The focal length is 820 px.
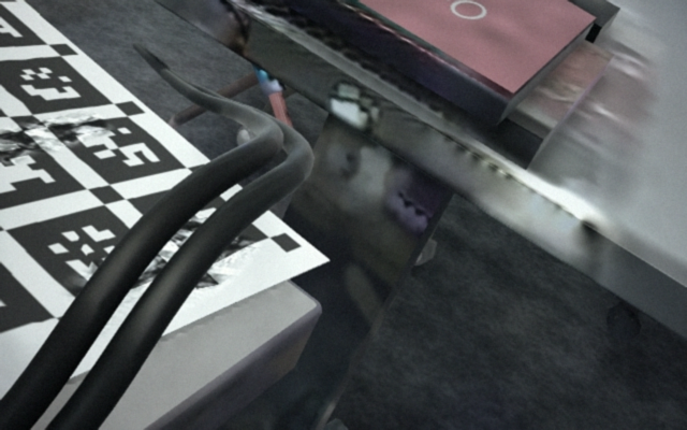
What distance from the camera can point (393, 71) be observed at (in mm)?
497

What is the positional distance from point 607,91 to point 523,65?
0.236 m

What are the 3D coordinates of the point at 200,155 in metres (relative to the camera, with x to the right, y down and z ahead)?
(-0.060, -0.025, 0.345)

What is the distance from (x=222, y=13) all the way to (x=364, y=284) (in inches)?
10.06

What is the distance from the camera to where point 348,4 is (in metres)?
0.475

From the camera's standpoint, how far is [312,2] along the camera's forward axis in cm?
48.0

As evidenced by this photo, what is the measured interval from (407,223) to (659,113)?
25.6 centimetres

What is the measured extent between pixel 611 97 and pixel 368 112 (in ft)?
0.963

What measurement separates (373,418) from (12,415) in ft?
4.212

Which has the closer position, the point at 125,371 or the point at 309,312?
the point at 125,371

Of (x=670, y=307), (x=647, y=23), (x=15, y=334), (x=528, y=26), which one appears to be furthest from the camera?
(x=647, y=23)

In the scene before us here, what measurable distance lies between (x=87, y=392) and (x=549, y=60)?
1.483 feet

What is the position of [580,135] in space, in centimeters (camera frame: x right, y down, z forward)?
(16.5, -5.5, 57.5)

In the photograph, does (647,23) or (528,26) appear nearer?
(528,26)

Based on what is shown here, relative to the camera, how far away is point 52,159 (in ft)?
0.987

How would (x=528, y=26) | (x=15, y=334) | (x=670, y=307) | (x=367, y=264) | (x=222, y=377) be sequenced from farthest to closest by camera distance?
(x=367, y=264) > (x=528, y=26) > (x=670, y=307) > (x=222, y=377) > (x=15, y=334)

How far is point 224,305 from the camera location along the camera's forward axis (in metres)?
0.272

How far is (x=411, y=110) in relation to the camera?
48.8 cm

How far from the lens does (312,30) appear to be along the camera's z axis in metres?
0.512

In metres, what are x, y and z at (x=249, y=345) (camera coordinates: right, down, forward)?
(-0.030, 0.042, 0.264)

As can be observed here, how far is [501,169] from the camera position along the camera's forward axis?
469 mm

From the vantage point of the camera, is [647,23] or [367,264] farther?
[647,23]

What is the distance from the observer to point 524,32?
22.24 inches
